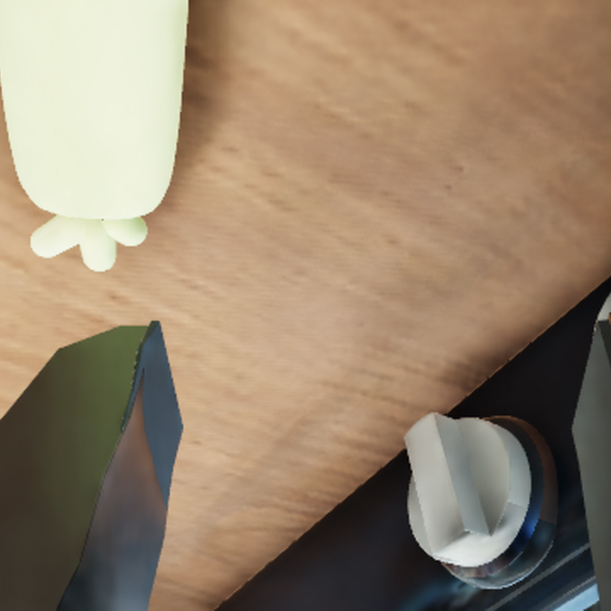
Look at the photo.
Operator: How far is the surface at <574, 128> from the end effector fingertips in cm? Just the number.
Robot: 5.3
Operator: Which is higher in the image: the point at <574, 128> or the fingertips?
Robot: the point at <574, 128>
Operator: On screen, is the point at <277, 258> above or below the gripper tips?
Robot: above
